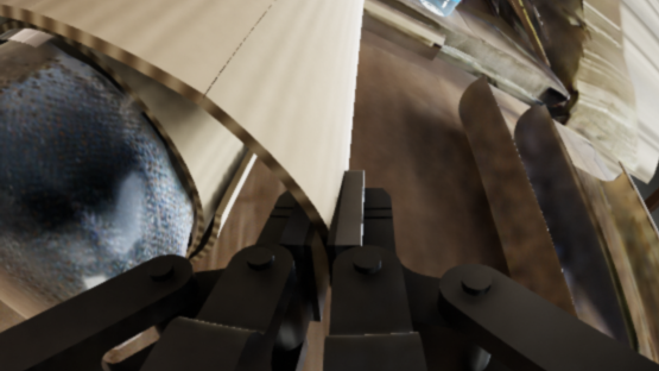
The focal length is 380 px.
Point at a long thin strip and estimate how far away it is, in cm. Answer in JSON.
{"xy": [431, 45], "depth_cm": 57.5}
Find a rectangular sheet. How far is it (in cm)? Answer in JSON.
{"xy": [226, 41], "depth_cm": 7.0}
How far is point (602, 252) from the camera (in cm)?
24.6
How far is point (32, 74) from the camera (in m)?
0.07
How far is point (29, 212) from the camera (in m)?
0.06
